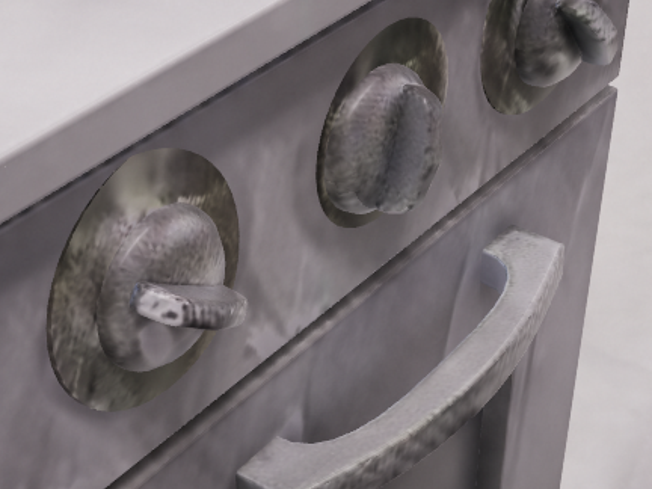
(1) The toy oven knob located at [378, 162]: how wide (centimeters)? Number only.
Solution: 2.6
